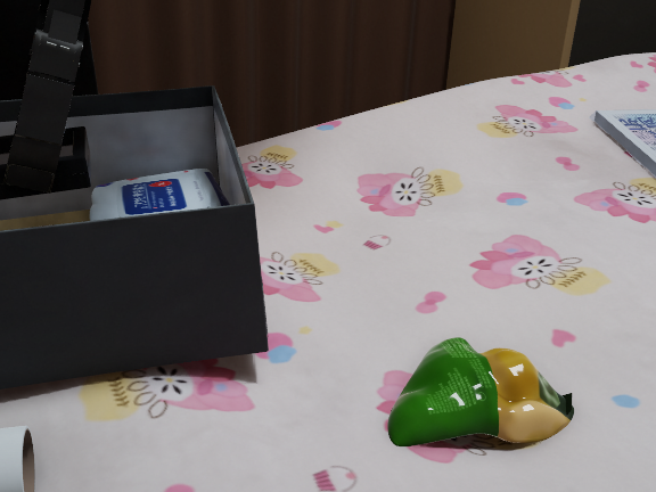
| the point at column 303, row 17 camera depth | 207 centimeters |
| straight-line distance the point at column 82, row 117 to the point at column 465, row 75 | 161 centimeters |
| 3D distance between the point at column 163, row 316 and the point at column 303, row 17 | 169 centimeters |
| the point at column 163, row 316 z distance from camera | 51 centimeters |
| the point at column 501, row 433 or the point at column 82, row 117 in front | The point at column 501, row 433 |
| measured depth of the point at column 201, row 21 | 195 centimeters |
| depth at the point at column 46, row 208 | 71 centimeters |
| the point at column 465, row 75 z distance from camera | 215 centimeters |
